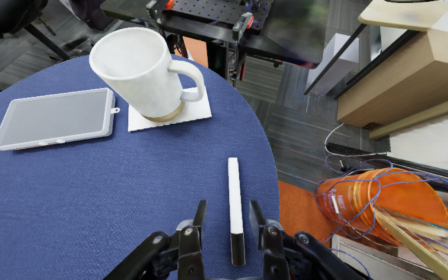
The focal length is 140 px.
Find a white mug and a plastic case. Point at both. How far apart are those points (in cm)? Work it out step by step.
White mug: at (154, 88), depth ≈ 17.1 cm
Plastic case: at (52, 122), depth ≈ 23.3 cm
Gap across the image ≈ 20.8 cm
Depth gap = 23.3 − 17.1 = 6.2 cm
Total distance = √(gap across the image² + depth gap²) = √(20.8² + 6.2²) = 21.7 cm
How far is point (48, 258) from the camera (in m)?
0.187
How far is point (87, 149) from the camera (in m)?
0.242
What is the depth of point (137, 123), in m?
0.254
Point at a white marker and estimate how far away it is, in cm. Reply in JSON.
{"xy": [235, 175], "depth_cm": 21.3}
